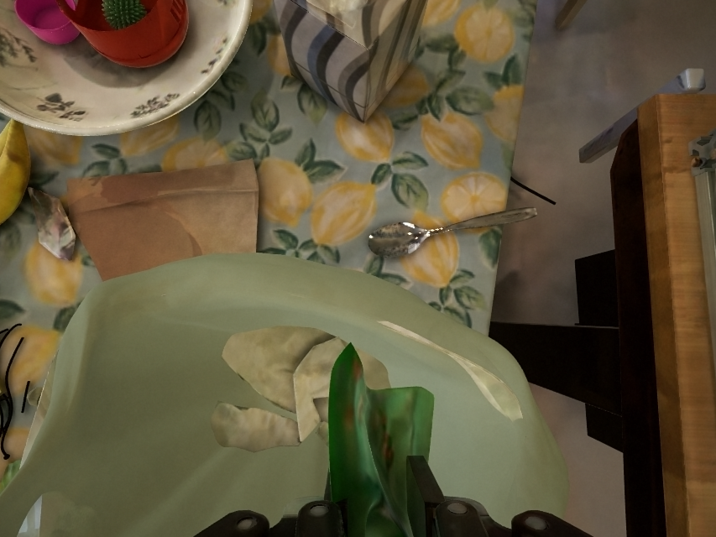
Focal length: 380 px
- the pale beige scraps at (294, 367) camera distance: 0.372 m
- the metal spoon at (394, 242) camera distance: 0.446 m
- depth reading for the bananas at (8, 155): 0.413 m
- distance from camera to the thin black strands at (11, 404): 0.408 m
